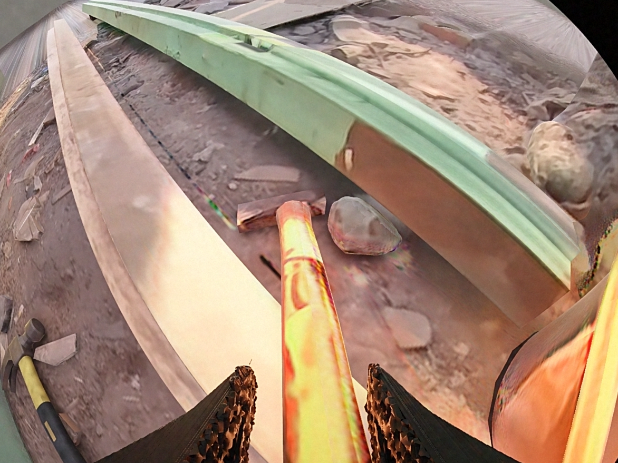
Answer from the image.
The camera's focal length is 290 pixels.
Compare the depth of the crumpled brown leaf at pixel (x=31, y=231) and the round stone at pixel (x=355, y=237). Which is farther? crumpled brown leaf
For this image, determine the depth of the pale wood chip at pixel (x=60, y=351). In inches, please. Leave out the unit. 9
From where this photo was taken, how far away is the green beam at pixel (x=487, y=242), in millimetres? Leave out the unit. 157
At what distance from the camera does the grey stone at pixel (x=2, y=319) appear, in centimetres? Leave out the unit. 23
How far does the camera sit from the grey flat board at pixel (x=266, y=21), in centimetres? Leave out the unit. 46
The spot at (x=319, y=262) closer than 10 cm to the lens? no
